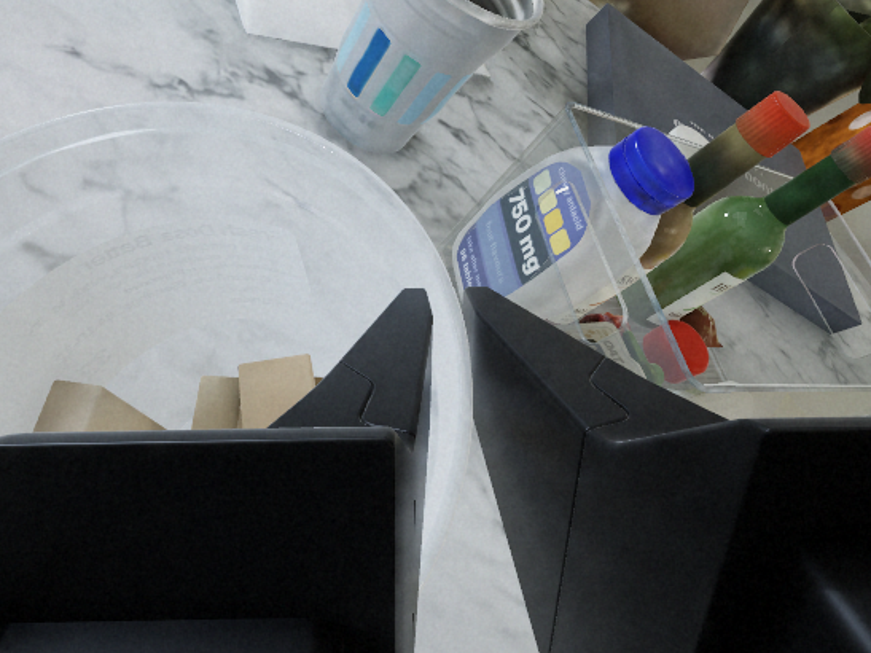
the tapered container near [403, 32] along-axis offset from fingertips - 26.6 cm
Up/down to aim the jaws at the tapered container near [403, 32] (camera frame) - up
